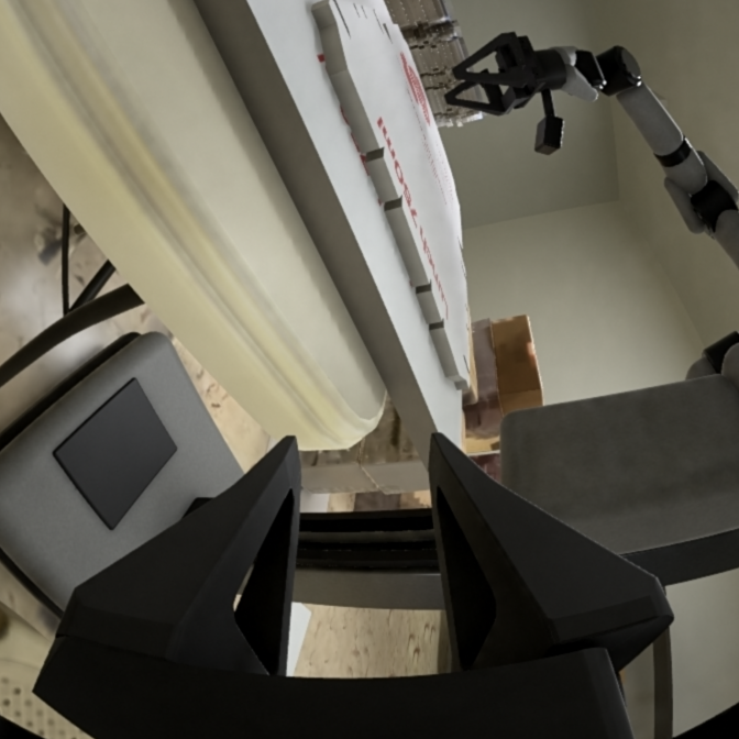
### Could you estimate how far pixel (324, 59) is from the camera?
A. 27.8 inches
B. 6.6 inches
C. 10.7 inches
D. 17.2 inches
B. 6.6 inches

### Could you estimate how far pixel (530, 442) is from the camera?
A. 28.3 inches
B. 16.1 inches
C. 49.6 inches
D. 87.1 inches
B. 16.1 inches

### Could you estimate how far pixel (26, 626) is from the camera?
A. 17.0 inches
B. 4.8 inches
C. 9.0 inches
C. 9.0 inches

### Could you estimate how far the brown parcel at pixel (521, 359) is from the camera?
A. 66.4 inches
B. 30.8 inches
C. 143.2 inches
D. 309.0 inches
A. 66.4 inches

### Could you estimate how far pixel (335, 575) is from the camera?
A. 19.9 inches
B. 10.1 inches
A. 19.9 inches

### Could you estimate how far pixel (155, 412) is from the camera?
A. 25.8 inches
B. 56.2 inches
A. 25.8 inches

